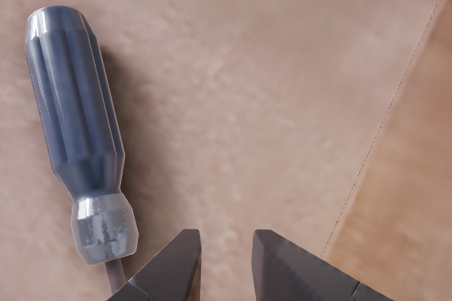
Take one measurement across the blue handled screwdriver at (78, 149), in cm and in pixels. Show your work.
Real span ≈ 2.6 cm
Edges: (49, 157), (121, 140)
Apparent span = √((121 - 49)² + (157 - 140)²) = 74 px
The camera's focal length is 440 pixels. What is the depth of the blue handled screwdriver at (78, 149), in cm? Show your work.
Distance = focal length × real span / apparent span = 440 × 2.6 / 74 = 15.5 cm
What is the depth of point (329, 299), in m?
0.07
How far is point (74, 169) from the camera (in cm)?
15.3
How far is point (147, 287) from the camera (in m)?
0.07
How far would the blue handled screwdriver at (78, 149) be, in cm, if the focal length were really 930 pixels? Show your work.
Distance = focal length × real span / apparent span = 930 × 2.6 / 74 = 32.7 cm
